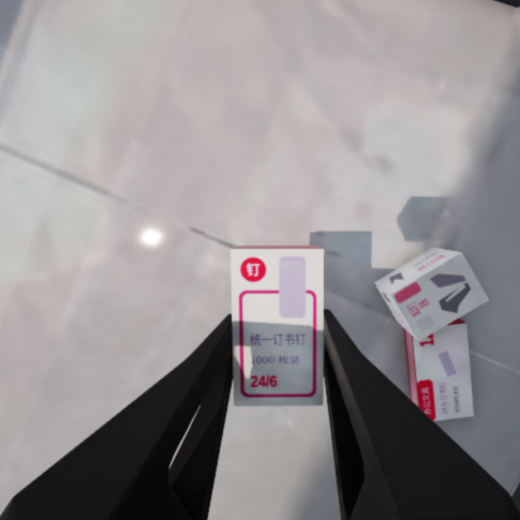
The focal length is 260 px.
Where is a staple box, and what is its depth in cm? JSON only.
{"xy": [276, 376], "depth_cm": 10.8}
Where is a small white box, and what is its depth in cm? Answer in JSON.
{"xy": [441, 287], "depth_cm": 15.7}
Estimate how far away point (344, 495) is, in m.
0.077
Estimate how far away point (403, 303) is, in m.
0.158
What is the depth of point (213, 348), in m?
0.085
